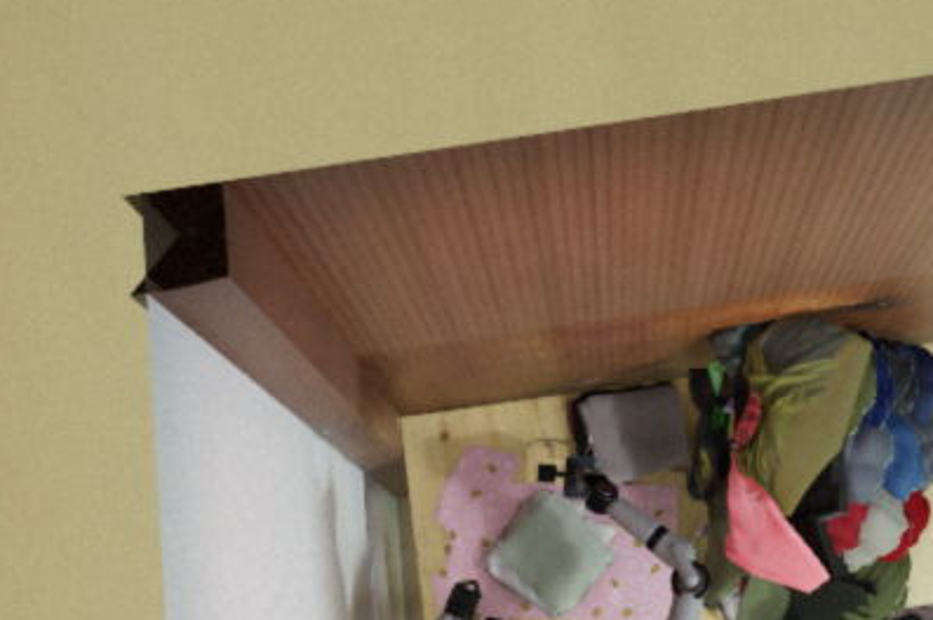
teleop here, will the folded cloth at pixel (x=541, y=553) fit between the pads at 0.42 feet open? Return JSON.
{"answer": false}

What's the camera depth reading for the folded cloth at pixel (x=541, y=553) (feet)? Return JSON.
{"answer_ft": 13.7}

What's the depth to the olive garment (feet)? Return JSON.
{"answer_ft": 12.5}

